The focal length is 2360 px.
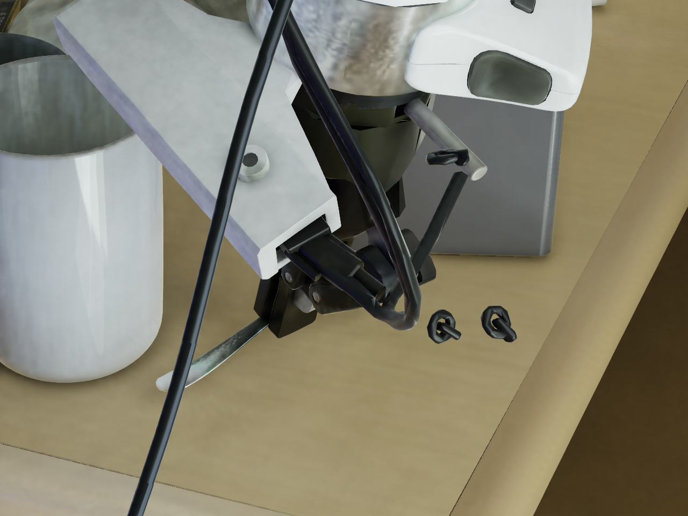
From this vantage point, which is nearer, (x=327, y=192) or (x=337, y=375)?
(x=327, y=192)

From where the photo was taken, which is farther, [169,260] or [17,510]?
[169,260]

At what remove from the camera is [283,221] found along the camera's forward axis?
2.714 feet

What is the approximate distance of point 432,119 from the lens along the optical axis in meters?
0.89

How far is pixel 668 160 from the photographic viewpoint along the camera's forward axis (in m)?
1.20

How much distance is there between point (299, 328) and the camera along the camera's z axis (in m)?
1.03

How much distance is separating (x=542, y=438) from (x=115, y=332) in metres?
0.19

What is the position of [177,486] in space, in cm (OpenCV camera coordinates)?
(-6.9, 9.5, 98.1)

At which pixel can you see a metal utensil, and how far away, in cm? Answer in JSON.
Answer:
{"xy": [196, 369], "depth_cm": 101.5}

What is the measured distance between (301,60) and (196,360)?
336 mm

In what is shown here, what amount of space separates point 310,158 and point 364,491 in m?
0.19

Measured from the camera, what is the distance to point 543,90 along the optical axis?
2.863 feet

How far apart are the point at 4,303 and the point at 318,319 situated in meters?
0.15

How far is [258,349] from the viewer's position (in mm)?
1062

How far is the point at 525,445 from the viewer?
1.00 meters

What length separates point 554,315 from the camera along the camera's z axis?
108.2cm

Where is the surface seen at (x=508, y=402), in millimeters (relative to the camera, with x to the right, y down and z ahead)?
(71, 63, 1027)

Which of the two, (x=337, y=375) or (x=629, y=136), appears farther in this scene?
(x=629, y=136)
